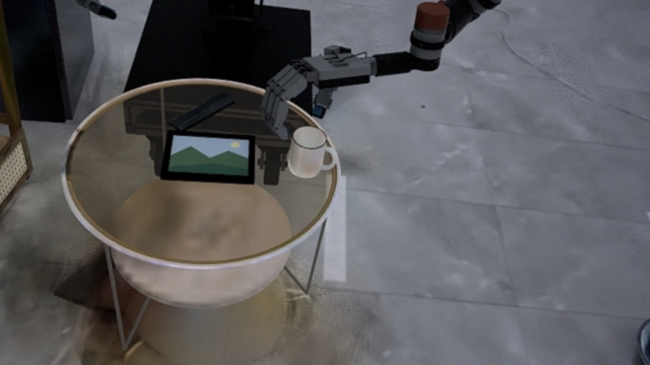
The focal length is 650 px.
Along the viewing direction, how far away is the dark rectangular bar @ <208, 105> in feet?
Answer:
5.2 ft
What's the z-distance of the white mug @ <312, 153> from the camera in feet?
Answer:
4.7 ft
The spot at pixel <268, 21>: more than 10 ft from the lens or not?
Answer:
Nope
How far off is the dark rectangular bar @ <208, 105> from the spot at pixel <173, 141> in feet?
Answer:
0.5 ft
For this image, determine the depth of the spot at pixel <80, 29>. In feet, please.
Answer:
7.2 ft
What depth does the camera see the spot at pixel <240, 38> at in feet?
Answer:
6.7 ft
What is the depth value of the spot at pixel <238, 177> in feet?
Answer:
4.8 ft
